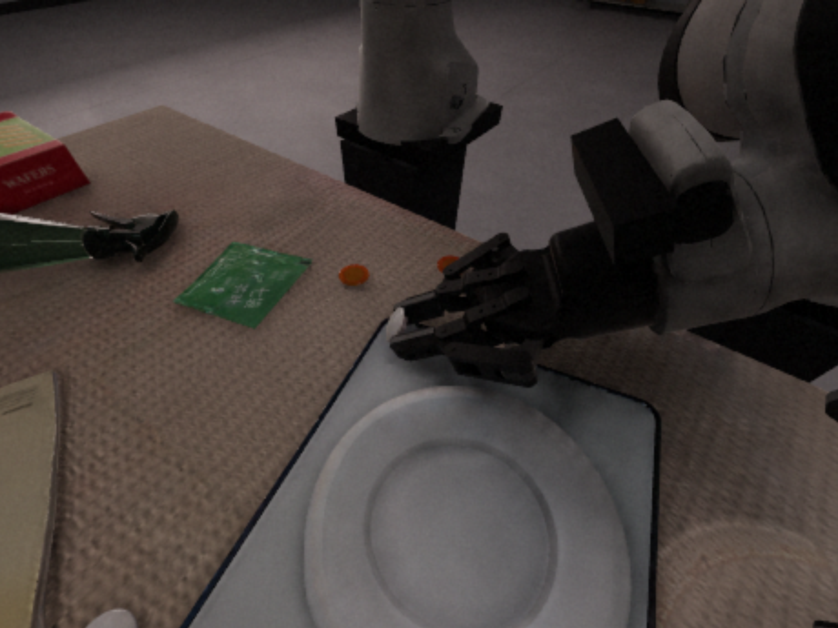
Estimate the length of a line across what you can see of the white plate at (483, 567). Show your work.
Physical size ≈ 17.9 cm
Opposite edges: (304, 542), (626, 542)
Size in pixels = 626 − 304 = 322 px
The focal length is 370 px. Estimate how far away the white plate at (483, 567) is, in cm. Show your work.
Distance = focal length × physical size ÷ size in pixels = 370 × 17.9 ÷ 322 = 20.6 cm
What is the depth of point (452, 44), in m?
0.467
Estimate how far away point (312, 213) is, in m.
0.437
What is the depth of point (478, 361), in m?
0.236
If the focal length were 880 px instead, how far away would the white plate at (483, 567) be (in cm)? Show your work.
Distance = focal length × physical size ÷ size in pixels = 880 × 17.9 ÷ 322 = 48.9 cm
